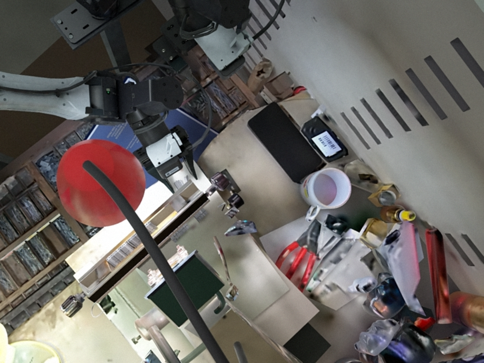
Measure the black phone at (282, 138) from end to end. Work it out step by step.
Physical size ≈ 16.9 cm
Edges: (260, 111), (309, 173)
Size in the image = √((309 − 260)² + (173 − 111)²) = 79 px
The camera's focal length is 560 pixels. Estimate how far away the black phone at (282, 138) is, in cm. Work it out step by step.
Distance from the camera = focal length × physical size ÷ size in the image = 560 × 16.9 ÷ 79 = 119.8 cm
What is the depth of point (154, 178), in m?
1.373
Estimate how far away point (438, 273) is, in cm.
110.9
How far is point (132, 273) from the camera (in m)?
1.057
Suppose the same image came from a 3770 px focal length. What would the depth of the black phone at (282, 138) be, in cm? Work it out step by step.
Distance from the camera = focal length × physical size ÷ size in the image = 3770 × 16.9 ÷ 79 = 806.5 cm
